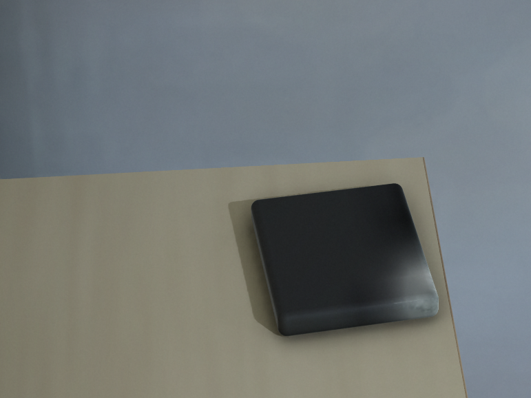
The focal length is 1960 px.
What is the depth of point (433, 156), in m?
1.60
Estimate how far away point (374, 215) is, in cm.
109.9
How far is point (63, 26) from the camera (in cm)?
147.2
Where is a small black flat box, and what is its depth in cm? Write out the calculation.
Pixel: (369, 237)
Edges: (263, 269), (422, 247)
Size in pixels = √((422 - 263)² + (269 - 247)²) = 161 px
Physical size ≈ 8.8 cm
Distance = focal length · physical size / size in pixels = 1960 · 8.8 / 161 = 107.1 cm
